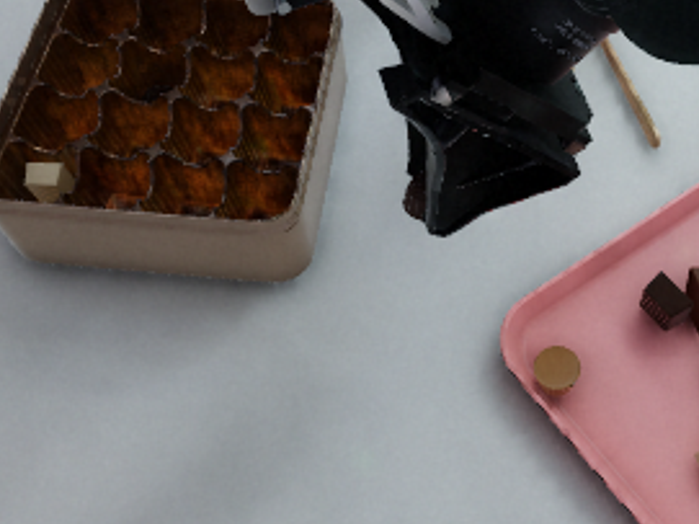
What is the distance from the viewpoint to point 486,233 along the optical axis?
1.687 feet

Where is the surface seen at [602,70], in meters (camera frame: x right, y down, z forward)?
(0.182, -0.135, 0.577)

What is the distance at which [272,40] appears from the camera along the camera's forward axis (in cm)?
55.8

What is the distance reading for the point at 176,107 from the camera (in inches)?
20.57

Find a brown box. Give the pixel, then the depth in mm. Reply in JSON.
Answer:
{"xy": [60, 223], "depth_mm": 483}

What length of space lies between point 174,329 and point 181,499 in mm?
102

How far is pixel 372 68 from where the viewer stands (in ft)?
1.947

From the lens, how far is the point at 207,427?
0.464 metres

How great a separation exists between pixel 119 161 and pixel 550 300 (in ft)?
0.874

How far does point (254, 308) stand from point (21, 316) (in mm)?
134

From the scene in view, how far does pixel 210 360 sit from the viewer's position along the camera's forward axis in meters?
0.485

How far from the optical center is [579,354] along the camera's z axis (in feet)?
1.514

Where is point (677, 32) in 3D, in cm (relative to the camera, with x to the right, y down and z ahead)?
(8.8, -6.1, 21.5)

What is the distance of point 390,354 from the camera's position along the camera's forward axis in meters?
0.477
